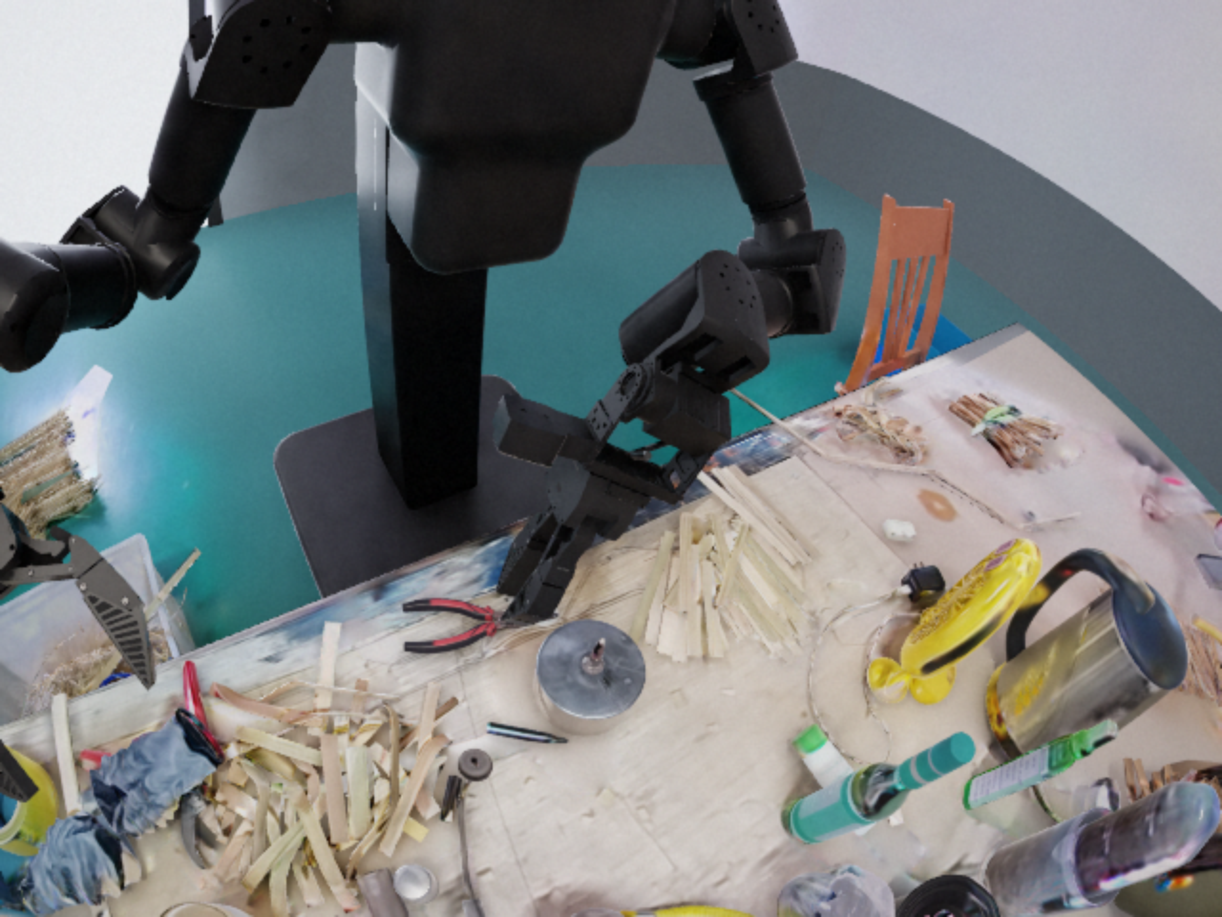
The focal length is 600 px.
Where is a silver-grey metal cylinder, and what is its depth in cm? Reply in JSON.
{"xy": [587, 700], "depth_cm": 49.2}
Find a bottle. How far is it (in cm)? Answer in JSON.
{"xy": [1167, 810], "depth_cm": 26.5}
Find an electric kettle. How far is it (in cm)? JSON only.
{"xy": [1112, 633], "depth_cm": 43.8}
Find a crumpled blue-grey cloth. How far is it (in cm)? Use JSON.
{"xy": [188, 757], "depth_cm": 38.1}
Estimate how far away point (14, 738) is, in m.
0.343
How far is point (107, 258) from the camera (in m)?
0.366
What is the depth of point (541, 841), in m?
0.444
